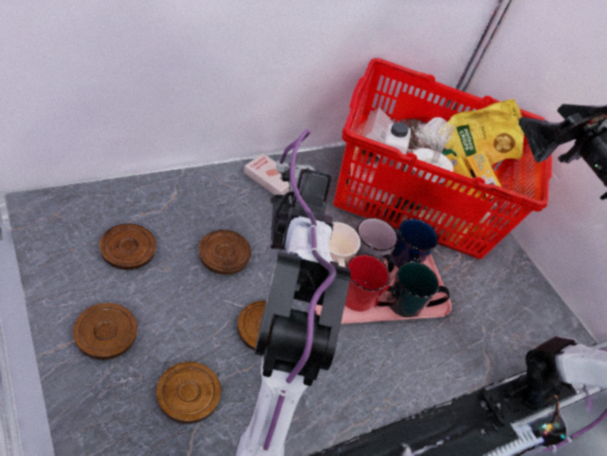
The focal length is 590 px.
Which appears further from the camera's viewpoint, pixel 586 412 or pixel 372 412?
pixel 586 412

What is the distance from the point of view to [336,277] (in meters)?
0.703

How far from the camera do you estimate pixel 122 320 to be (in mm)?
1089

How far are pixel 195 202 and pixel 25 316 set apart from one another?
1.367 ft

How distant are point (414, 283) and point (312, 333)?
0.642 m

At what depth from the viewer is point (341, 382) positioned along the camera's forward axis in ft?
3.661

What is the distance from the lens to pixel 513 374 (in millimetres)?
1211

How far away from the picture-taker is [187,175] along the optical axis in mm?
1370

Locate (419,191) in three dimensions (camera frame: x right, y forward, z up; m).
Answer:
(0.251, 1.285, 0.079)

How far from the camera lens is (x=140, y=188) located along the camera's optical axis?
4.312 feet

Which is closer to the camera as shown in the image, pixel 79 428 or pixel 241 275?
pixel 79 428

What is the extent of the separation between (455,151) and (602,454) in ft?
2.331

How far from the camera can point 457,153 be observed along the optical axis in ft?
4.696

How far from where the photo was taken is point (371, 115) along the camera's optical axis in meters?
1.485

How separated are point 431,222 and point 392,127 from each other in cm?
24.7

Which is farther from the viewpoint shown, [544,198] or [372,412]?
[544,198]

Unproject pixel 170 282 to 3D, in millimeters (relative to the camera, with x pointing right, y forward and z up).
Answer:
(-264, 1175, -108)

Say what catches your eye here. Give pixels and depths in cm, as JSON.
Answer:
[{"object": "brown coaster", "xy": [119, 239], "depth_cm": 120.3}, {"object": "red basket", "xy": [471, 209], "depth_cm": 127.9}, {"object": "red cup", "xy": [365, 294], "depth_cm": 116.8}, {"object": "green cup", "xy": [423, 278], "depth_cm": 125.0}]
